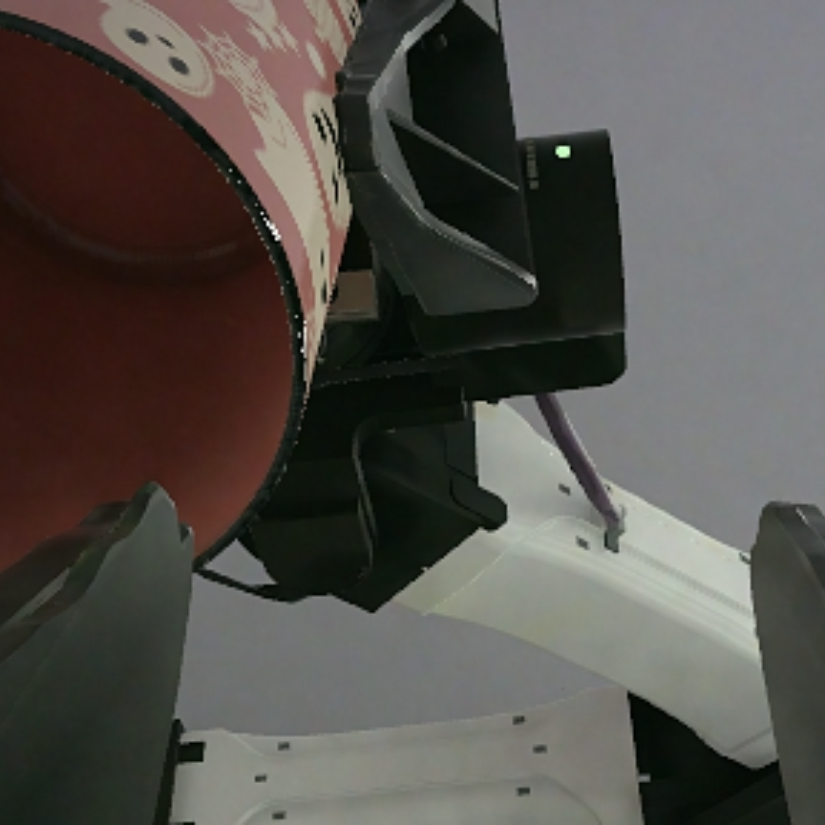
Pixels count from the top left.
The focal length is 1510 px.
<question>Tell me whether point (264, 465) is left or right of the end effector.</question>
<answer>Easy: left.</answer>
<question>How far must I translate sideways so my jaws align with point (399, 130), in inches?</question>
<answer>About 0.4 in to the left.</answer>
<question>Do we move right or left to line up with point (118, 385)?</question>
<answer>For point (118, 385), it's left.</answer>
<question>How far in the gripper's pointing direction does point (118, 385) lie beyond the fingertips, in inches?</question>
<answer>3.5 in along the approach axis.</answer>
